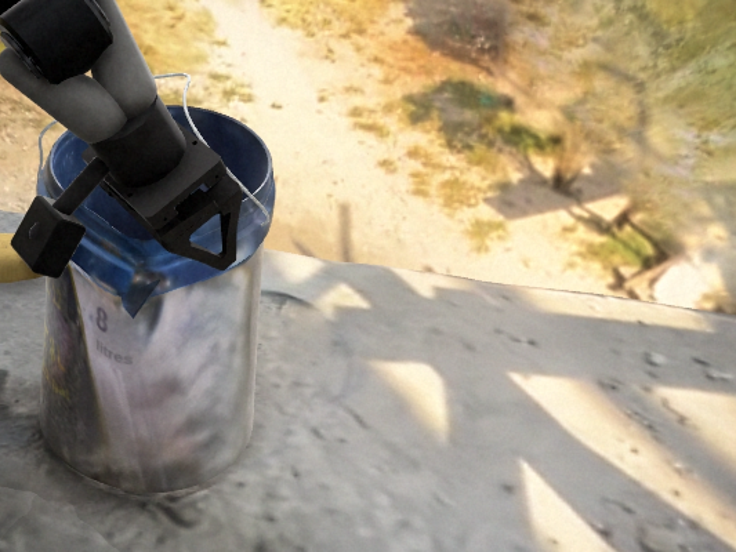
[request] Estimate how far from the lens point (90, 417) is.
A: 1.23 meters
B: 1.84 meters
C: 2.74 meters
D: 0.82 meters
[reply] D
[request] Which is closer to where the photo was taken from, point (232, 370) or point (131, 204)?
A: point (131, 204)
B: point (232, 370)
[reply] A
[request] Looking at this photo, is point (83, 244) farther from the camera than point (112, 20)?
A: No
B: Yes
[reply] B
